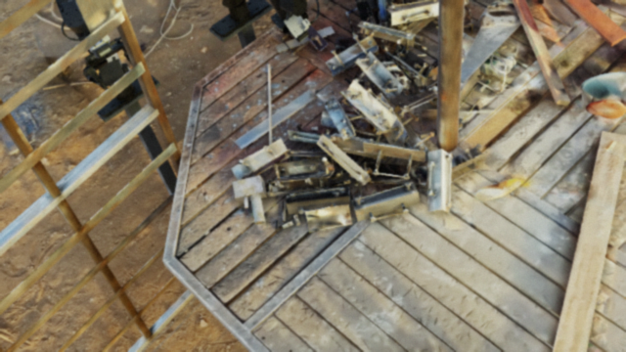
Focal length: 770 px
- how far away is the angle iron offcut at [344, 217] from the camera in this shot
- About 2.01 m
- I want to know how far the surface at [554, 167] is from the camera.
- About 2.01 m
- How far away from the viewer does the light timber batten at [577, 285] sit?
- About 1.77 m
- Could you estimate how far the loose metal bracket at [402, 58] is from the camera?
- About 2.30 m
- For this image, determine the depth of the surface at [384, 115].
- About 2.08 m
